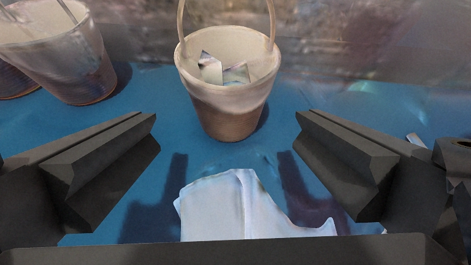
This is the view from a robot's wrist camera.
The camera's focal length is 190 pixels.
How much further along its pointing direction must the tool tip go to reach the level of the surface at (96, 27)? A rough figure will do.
approx. 8 centimeters
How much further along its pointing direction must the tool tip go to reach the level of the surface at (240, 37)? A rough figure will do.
approx. 5 centimeters
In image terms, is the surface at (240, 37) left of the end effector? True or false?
false
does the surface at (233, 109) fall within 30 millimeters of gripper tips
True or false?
true
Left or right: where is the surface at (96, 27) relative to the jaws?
left
